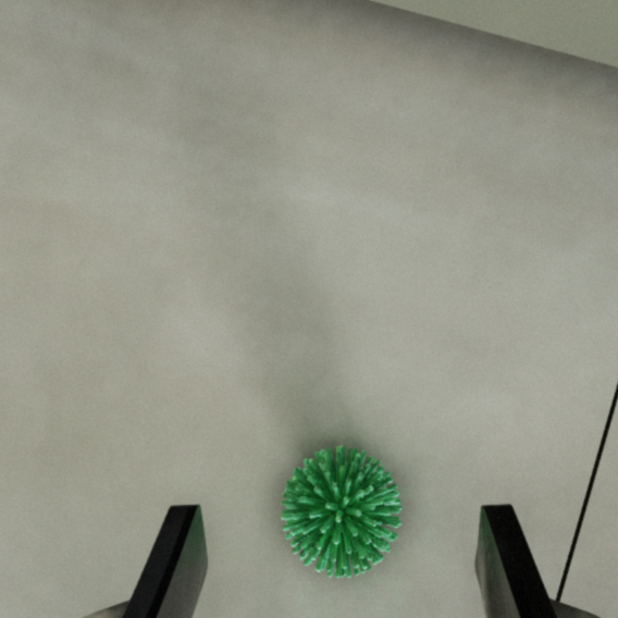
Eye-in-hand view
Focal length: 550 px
Query: Looking at this wrist-camera photo, should the end effector go up or down to be pointed right at the green spiky ball?
a: down
b: up
Result: a
Query: Looking at this wrist-camera photo, should the end effector go up or down to be pointed right at point 214,83?
a: down
b: up
Result: b
Query: Looking at this wrist-camera photo, should the end effector go up or down to be pointed right at point 229,14?
a: down
b: up
Result: b
Query: What left-right shift would put the TCP in line with the green spiky ball (centimeters)?
Result: right: 0.2 centimeters
